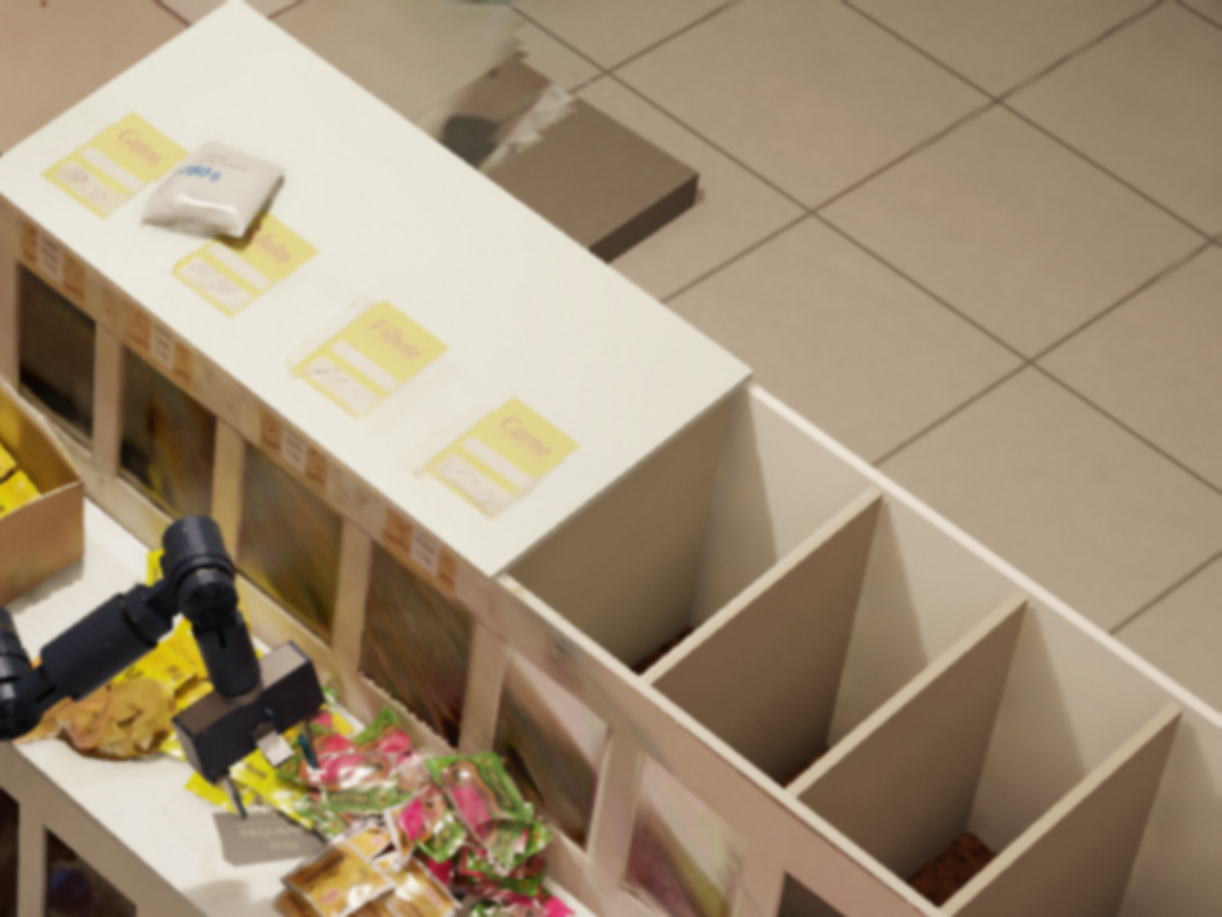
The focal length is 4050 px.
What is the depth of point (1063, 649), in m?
4.332
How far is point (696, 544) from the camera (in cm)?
469.4
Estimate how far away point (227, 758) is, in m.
4.386
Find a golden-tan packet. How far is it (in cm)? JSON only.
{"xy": [344, 888], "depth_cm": 449.3}
